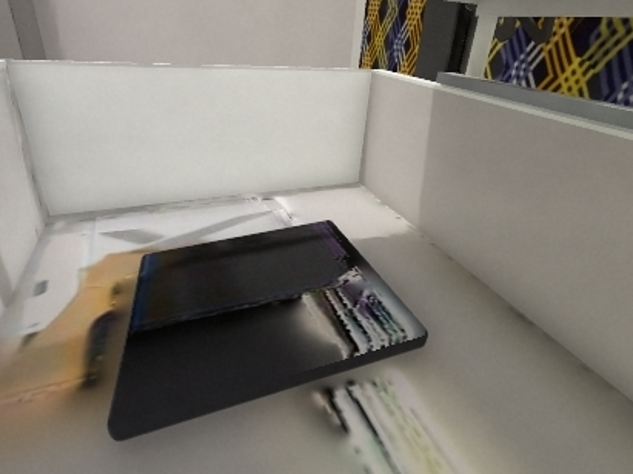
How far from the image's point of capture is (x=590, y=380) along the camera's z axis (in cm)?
15.5

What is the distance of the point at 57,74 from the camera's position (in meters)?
0.208

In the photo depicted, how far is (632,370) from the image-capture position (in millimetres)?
146

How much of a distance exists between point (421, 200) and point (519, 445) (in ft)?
0.502

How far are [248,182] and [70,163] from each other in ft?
0.376

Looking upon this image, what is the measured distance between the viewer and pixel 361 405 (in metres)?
0.138

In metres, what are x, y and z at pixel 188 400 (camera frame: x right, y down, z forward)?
(-0.041, 0.052, 0.123)

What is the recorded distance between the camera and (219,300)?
16.4cm

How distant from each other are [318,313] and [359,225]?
109 mm

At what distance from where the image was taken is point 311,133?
289mm

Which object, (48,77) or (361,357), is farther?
(48,77)

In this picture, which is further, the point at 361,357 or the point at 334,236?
the point at 334,236

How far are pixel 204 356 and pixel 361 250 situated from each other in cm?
12.0

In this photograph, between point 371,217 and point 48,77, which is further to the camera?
point 371,217

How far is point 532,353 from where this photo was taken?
0.166 metres

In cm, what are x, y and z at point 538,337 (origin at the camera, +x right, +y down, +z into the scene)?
(10.0, 4.5, 17.4)

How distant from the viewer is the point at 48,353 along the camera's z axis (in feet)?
0.486
